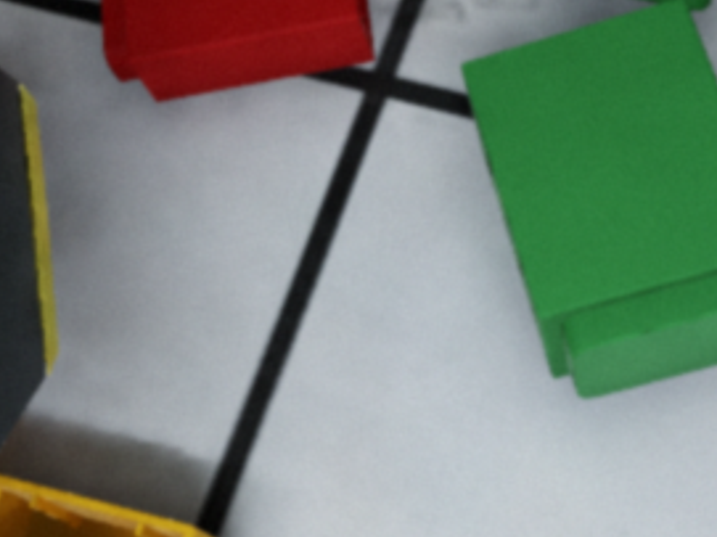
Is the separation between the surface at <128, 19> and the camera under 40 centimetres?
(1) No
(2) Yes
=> (2) Yes
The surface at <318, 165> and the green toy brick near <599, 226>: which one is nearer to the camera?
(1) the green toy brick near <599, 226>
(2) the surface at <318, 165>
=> (1) the green toy brick near <599, 226>
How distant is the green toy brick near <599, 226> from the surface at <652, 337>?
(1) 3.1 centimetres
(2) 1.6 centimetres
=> (2) 1.6 centimetres
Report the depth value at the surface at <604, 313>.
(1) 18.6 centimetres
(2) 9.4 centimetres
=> (1) 18.6 centimetres
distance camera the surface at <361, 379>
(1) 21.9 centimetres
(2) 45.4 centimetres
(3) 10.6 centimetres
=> (1) 21.9 centimetres
